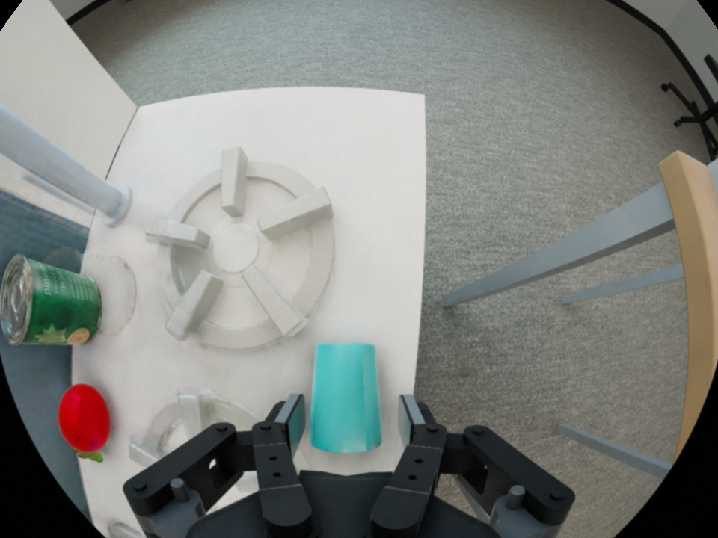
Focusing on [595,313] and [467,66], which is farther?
[467,66]

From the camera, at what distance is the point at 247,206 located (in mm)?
193

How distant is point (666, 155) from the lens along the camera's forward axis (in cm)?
80.0

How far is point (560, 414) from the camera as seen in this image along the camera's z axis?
0.612 m

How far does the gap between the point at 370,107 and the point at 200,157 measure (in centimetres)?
14.2

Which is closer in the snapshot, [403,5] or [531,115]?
[531,115]

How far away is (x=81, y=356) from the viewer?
0.170 m

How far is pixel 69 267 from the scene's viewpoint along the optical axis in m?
0.191

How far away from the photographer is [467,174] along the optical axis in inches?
29.36

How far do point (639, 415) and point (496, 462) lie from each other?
1.126 meters

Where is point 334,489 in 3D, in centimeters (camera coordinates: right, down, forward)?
(-0.7, 6.7, 7.3)

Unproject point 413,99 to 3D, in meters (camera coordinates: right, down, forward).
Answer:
(0.045, -0.139, 0.213)

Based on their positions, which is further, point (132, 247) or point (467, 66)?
point (467, 66)

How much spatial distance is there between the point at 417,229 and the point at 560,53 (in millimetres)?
1508

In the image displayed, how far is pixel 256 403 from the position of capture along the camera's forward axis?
0.550 feet

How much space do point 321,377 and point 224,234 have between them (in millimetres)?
114

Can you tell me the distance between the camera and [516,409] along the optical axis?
62.1 cm
